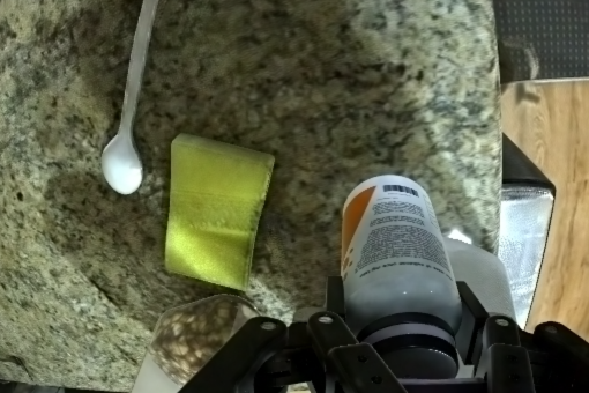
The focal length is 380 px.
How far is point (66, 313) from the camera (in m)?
0.373
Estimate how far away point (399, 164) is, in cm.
25.3
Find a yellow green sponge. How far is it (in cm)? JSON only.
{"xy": [222, 249], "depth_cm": 27.6}
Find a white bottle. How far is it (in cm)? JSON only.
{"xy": [385, 284], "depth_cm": 13.6}
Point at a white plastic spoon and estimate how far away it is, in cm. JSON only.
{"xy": [124, 182], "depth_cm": 25.5}
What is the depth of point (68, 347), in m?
0.418
